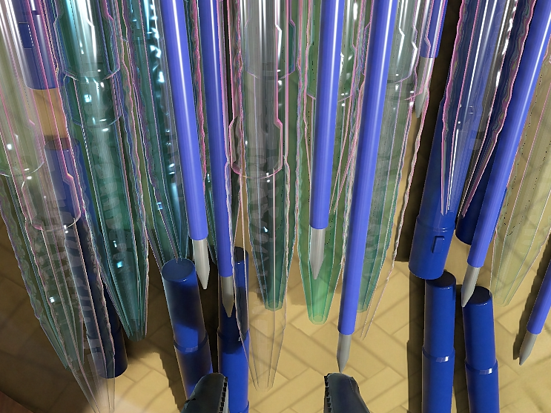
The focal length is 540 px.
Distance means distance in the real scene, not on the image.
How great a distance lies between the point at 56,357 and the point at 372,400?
7.8cm

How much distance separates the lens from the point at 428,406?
131mm

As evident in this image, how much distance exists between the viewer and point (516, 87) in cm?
8.9

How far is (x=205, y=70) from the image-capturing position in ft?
0.274

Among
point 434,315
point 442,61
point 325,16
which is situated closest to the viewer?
point 325,16

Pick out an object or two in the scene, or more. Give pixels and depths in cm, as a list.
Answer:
- blue plunger (482, 310): 11.5 cm
- clear pen barrel (109, 215): 8.9 cm
- blue ink cartridge (515, 121): 9.1 cm

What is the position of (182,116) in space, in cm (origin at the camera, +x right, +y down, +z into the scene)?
(-1.4, -1.3, 7.8)

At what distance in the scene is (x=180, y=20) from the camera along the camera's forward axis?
2.83 inches

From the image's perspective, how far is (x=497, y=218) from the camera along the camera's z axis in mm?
104

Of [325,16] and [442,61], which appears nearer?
[325,16]

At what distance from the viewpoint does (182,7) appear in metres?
0.071

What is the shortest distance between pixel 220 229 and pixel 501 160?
0.169 feet

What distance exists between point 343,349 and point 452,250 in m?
0.033

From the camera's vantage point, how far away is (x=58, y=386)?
127 millimetres

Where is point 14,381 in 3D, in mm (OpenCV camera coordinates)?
(-59, 40, 122)

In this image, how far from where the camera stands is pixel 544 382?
13.4 centimetres

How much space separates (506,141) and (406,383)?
69 millimetres

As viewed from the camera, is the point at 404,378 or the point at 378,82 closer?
the point at 378,82
